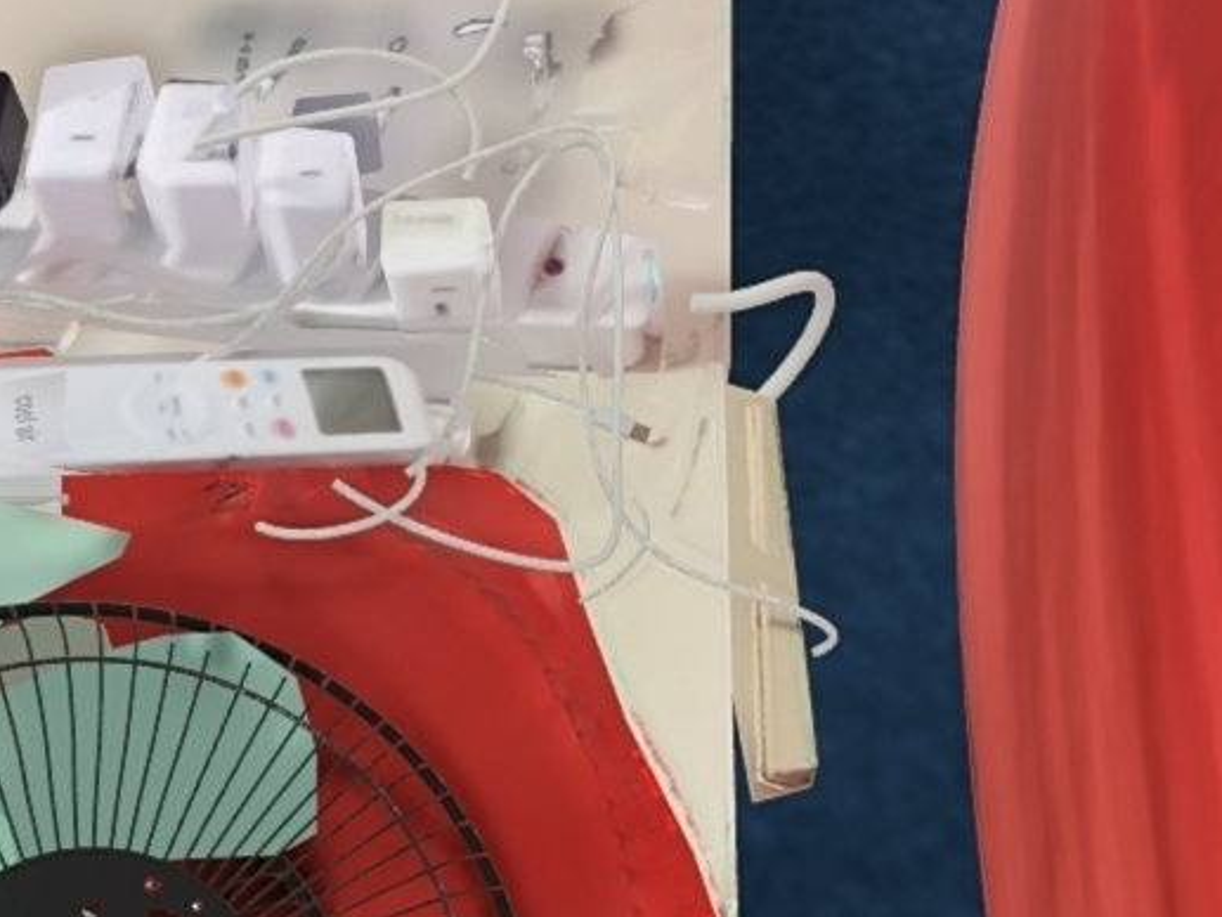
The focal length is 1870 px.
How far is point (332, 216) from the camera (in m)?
0.657
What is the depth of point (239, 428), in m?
0.641
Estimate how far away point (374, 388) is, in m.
0.653
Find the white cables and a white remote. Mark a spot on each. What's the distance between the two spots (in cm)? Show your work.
White cables: pixel (81, 308), depth ≈ 65.5 cm
White remote: pixel (152, 433), depth ≈ 63.8 cm
Difference across the image ≈ 5.1 cm
Depth difference = 65.5 - 63.8 = 1.7 cm
Total distance = √(difference across the image² + depth difference²) = √(5.1² + 1.7²) = 5.4 cm
